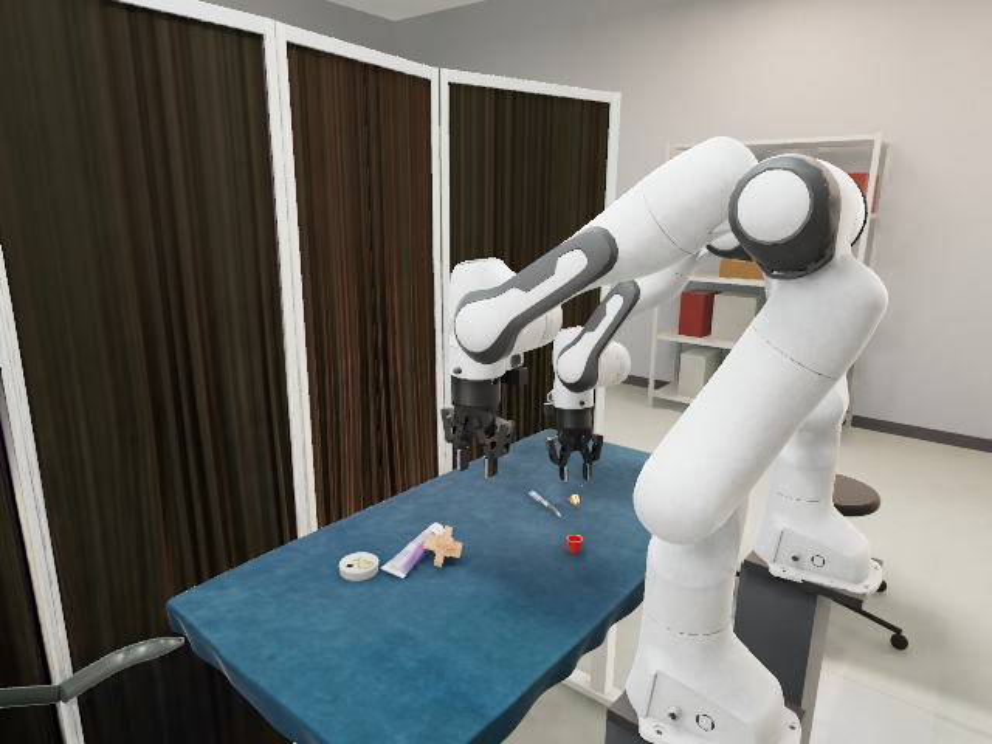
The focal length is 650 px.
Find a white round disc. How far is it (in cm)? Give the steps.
Pixel: (361, 568)
Edges: (339, 566), (377, 566)
Size in pixels = 377 - 339 = 38 px
Actual size: about 6.9 cm
Distance = focal length * actual size / size in pixels = 650 * 6.9 / 38 = 118.0 cm
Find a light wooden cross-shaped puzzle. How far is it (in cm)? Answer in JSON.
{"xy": [453, 547], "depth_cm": 123.4}
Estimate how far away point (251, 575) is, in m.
1.20
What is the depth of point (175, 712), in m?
1.35
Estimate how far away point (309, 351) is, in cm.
149.1
